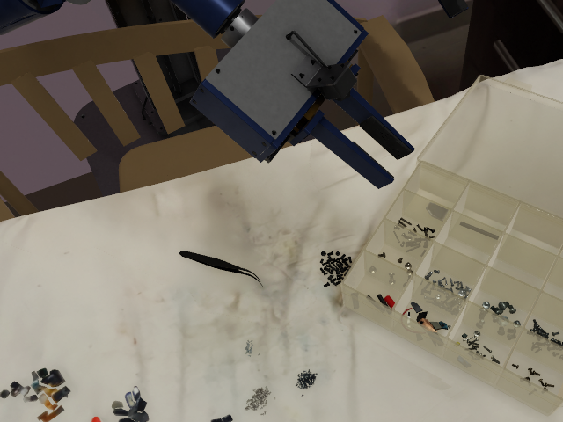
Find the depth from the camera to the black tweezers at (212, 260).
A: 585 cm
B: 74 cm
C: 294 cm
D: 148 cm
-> B
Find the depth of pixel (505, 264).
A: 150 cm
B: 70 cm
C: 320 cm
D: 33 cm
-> B
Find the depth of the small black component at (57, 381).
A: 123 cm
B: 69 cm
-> B
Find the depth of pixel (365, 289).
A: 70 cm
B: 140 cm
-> A
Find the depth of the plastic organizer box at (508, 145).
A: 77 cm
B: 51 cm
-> A
